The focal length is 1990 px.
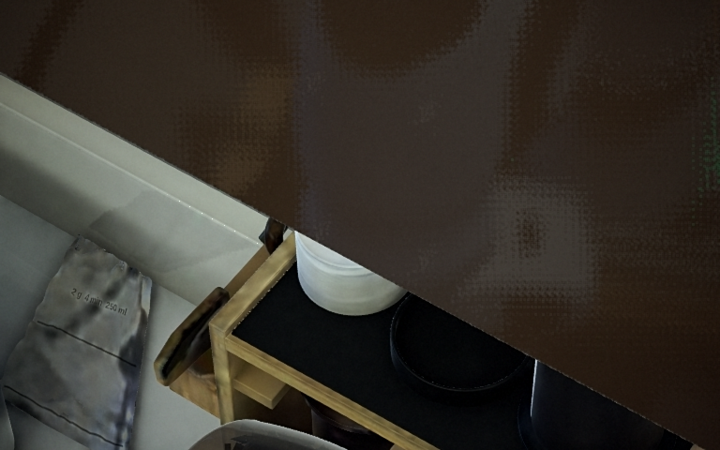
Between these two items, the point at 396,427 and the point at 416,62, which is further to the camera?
the point at 396,427

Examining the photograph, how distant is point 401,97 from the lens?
49.7 centimetres

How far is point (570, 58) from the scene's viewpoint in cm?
44.9

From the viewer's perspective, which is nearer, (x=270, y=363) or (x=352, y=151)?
(x=352, y=151)

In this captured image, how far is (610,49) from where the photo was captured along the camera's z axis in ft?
1.44

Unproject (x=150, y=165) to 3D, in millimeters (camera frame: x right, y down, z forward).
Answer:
(-134, -38, 1267)

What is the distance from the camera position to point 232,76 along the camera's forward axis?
53.7cm

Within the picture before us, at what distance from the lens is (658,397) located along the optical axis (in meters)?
0.52

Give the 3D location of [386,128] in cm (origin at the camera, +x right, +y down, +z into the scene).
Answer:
(0.7, -2.5, 51.0)

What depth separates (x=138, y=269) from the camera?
1.34 m

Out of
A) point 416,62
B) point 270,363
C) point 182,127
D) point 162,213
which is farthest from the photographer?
point 162,213

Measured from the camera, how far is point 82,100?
59.4cm

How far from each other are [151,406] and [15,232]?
18.0 cm

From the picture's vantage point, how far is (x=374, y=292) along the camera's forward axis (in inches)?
41.51

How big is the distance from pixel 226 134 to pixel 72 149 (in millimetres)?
742

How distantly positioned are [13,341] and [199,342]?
10.03 inches

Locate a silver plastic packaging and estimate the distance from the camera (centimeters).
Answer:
[80,350], 129.0 centimeters

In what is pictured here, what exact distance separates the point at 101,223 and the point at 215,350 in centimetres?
27.8
